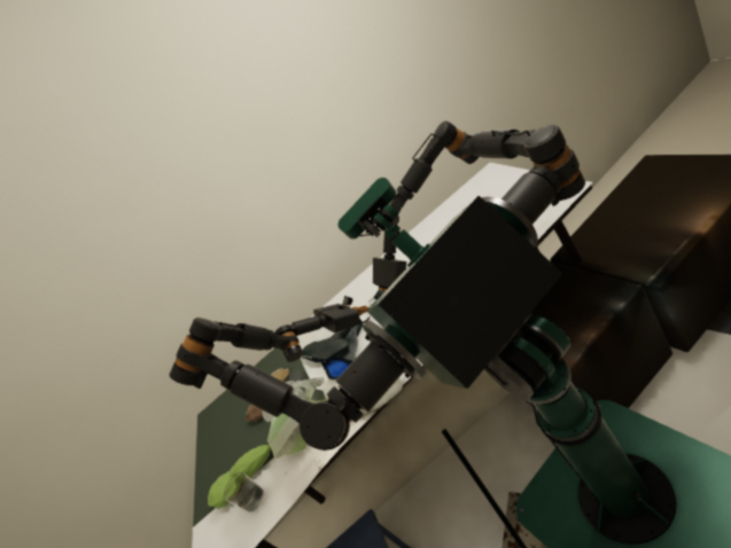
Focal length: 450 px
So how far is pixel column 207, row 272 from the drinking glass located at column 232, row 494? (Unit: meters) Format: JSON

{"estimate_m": 0.91}

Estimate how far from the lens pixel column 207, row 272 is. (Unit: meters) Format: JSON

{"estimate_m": 1.92}

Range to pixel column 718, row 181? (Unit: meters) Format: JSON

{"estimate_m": 1.72}

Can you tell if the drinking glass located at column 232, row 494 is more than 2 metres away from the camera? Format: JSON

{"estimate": false}

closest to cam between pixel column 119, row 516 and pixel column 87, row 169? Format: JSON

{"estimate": "pixel column 87, row 169"}

